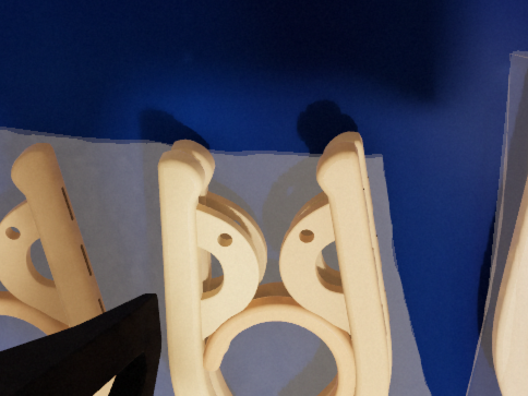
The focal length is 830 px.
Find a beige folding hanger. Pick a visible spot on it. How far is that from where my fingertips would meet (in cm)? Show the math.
Where the fingertips would meet: pixel (349, 319), depth ≈ 18.6 cm
Beige folding hanger: pixel (223, 308), depth ≈ 25.1 cm
Forward = object depth - fingertip depth = 25.1 - 18.6 = 6.5 cm
Right of the fingertips ≈ -3.7 cm
Down from the fingertips ≈ 0.9 cm
Straight-line distance = √(forward² + right² + down²) = √(6.5² + (-3.7)² + 0.9²) = 7.5 cm
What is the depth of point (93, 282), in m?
0.261
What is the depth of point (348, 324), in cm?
25.3
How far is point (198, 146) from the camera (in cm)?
24.2
